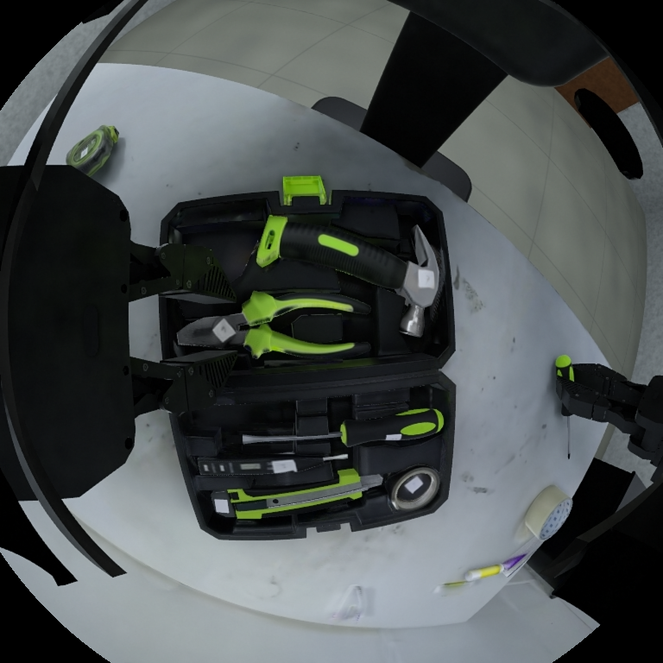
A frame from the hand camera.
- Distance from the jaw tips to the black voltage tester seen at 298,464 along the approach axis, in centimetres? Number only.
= 0.7
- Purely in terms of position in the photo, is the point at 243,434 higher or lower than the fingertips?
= Lower
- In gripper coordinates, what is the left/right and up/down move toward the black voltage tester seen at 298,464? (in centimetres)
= 5.7 right / 11.3 down
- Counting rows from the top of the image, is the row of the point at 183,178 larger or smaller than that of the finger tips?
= Smaller
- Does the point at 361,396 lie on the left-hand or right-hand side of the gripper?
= right
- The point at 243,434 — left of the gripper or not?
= No
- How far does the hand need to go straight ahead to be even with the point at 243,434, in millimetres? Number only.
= 10
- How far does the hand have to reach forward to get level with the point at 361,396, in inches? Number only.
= 1.0
